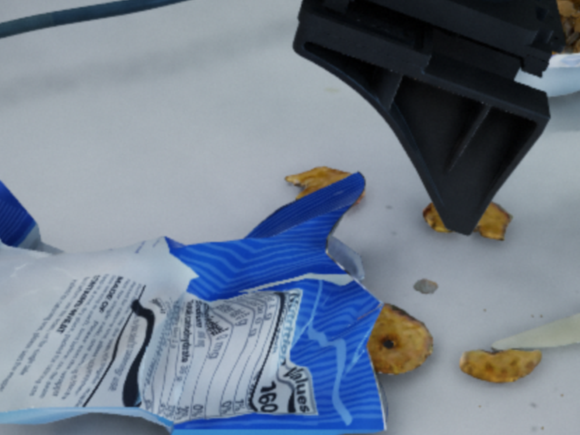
closest between the point at <132, 383> and the point at <243, 100> - The point at <132, 383>
nearer to lens (the point at <339, 81> / the open blue snack bag at <194, 318>) - The open blue snack bag at <194, 318>
the point at <552, 392> distance from lens - 33.9 cm
the point at <406, 70> vs the point at <168, 153> farther - The point at <168, 153>
